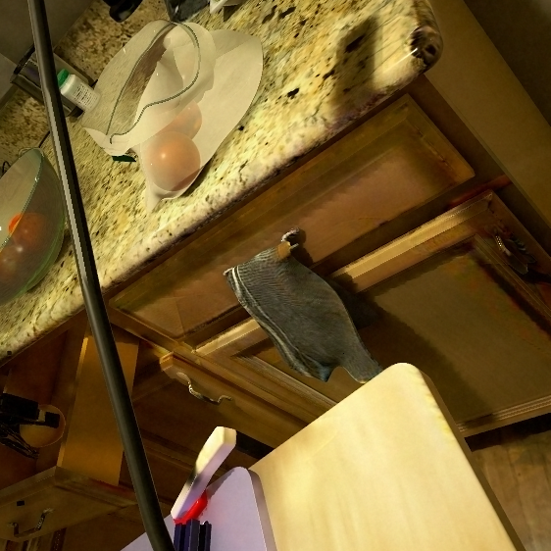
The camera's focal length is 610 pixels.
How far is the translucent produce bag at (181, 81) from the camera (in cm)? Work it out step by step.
Actual size ≈ 19.6 cm
Opposite edges: (120, 161), (221, 29)
Size in pixels = √((221 − 120)² + (161 − 29)²) = 166 px
Distance from the camera = focal length × actual size ÷ size in pixels = 610 × 19.6 ÷ 166 = 72.0 cm
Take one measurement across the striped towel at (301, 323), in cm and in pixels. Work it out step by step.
Actual size ≈ 12.4 cm
Opposite edges: (274, 344), (346, 290)
Size in pixels = √((346 − 274)² + (344 − 290)²) = 90 px
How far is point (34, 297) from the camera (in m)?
0.934
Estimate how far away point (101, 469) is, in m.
0.842
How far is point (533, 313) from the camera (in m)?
0.872
